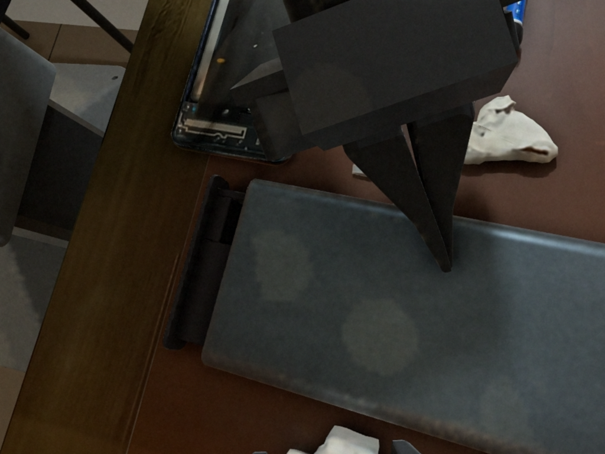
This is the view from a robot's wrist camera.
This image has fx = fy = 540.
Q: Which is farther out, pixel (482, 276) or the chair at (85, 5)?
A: The chair at (85, 5)
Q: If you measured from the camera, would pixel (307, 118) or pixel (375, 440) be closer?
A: Pixel (307, 118)
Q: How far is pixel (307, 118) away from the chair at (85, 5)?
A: 108.2 centimeters
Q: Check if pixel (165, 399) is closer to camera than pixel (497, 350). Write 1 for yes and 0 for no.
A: 0
